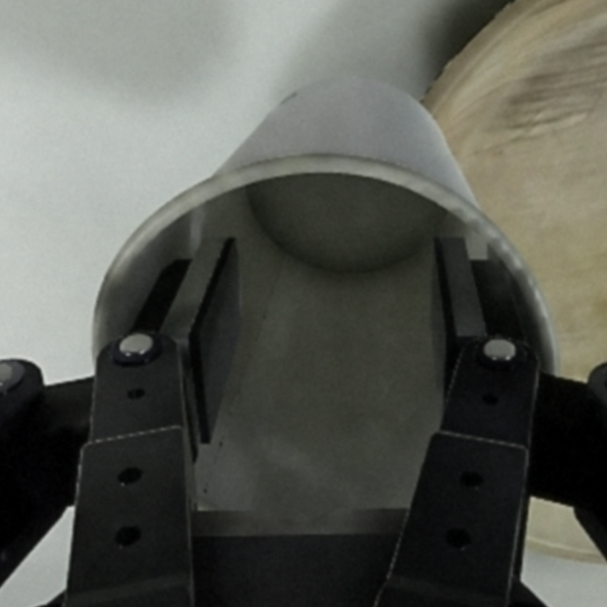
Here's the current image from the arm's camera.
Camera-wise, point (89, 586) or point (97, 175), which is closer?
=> Point (89, 586).
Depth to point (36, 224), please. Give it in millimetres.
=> 293 mm.
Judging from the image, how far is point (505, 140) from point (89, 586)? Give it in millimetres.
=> 208 mm.
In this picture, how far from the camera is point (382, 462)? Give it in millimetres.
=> 174 mm.
